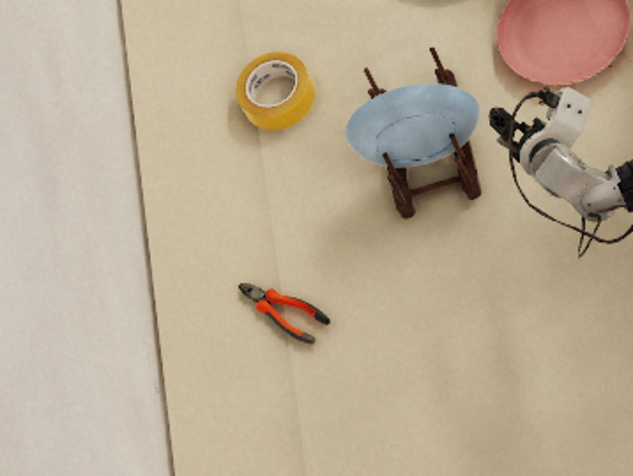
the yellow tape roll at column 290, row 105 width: 11 cm
